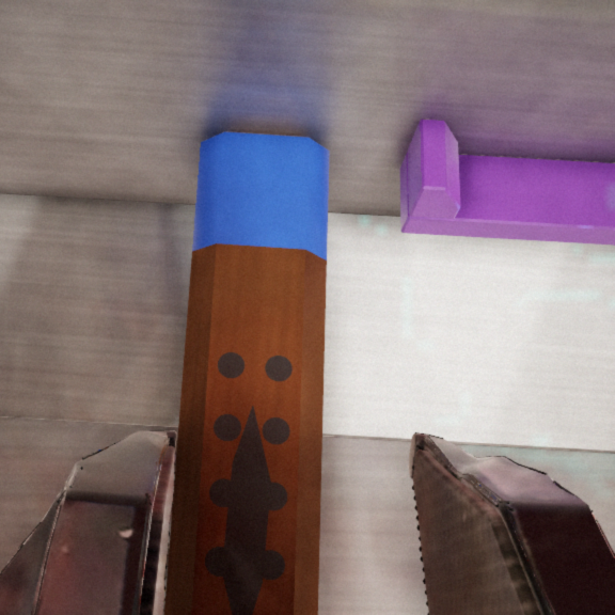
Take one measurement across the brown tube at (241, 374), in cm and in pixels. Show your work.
Actual size ≈ 1.7 cm
Edge pixels: (182, 372), (323, 377)
Size in pixels = √((323 - 182)² + (377 - 372)²) = 141 px
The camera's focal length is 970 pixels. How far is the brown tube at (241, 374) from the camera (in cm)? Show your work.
Depth = focal length · actual size / size in pixels = 970 · 1.7 / 141 = 11.7 cm
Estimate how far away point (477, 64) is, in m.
0.111
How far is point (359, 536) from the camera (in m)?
0.140
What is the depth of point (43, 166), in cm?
13.9
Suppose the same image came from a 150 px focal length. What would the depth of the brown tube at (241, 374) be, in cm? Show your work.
Depth = focal length · actual size / size in pixels = 150 · 1.7 / 141 = 1.8 cm
